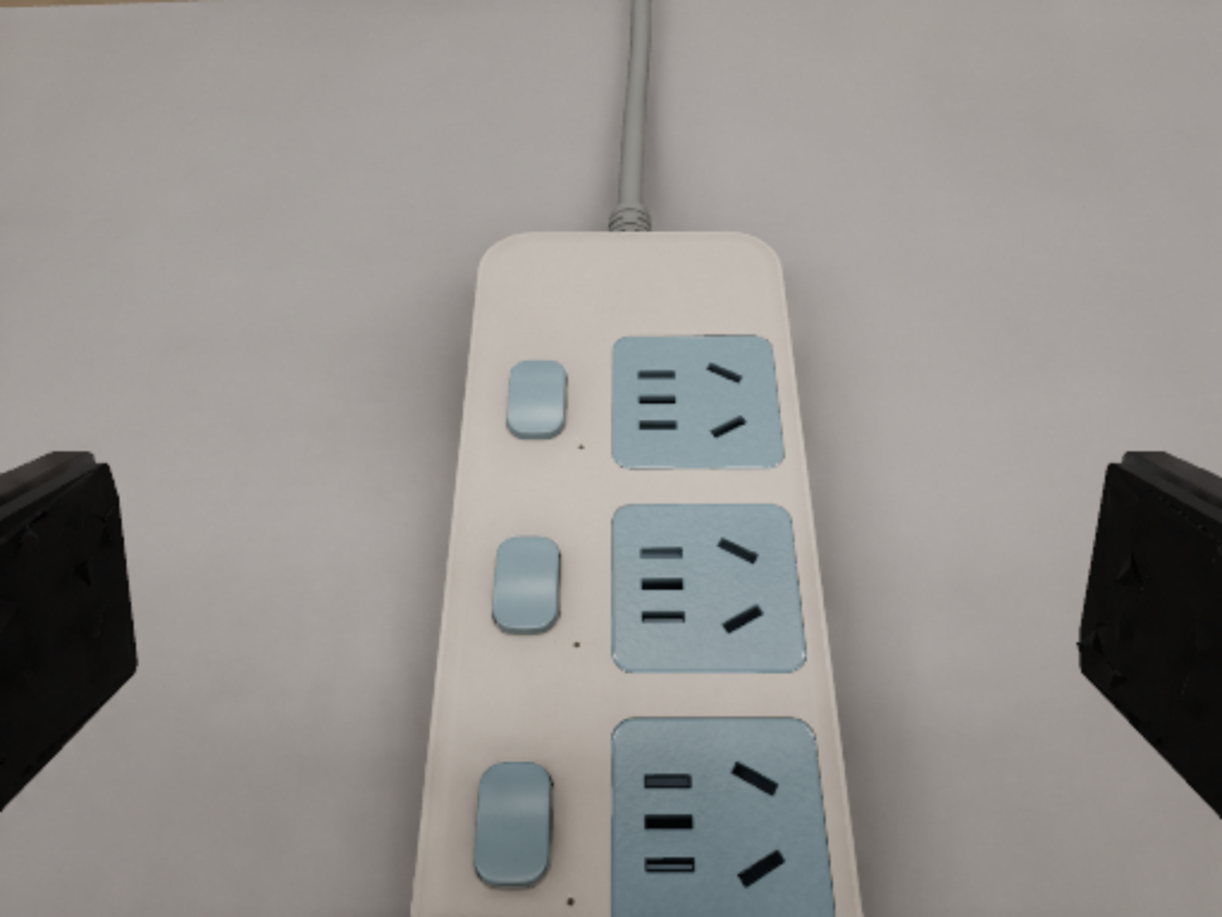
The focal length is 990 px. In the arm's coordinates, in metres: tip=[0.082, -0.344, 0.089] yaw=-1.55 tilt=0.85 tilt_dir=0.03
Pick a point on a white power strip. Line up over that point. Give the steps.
White power strip: at (659, 760)
Going straight down, the gripper lands at: (614, 774)
Offset right in the picture ≈ 0.007 m
Offset up in the picture ≈ 0.003 m
Picture right, in the arm's axes = (cos(yaw), sin(yaw)) = (cos(-1.55), sin(-1.55)) = (0.021, -1.000)
Picture up, in the arm's axes = (-sin(yaw), cos(yaw)) = (1.000, 0.021)
Move = offset right · picture right + offset up · picture up = 0.007 · (0.021, -1.000) + 0.003 · (1.000, 0.021) = (0.003, -0.007) m
New position = tip + move = (0.082, -0.344) + (0.003, -0.007) = (0.085, -0.351) m
Length of the move = √(0.003² + (-0.007)²) = 0.008 m
Lined up before moving (within 0.02 m)? 0.008 < 0.02, so yes
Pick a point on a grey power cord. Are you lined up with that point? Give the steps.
Grey power cord: at (633, 177)
Going straight down, the gripper lands at: (614, 774)
Offset right in the picture ≈ 0.005 m
Offset up in the picture ≈ 0.155 m
Picture right, in the arm's axes = (cos(yaw), sin(yaw)) = (cos(-1.55), sin(-1.55)) = (0.021, -1.000)
Picture up, in the arm's axes = (-sin(yaw), cos(yaw)) = (1.000, 0.021)
Move = offset right · picture right + offset up · picture up = 0.005 · (0.021, -1.000) + 0.155 · (1.000, 0.021) = (0.155, -0.002) m
New position = tip + move = (0.082, -0.344) + (0.155, -0.002) = (0.237, -0.346) m
Length of the move = √(0.155² + (-0.002)²) = 0.155 m
Lined up (within 0.02 m)? 0.155 ≥ 0.02, so no
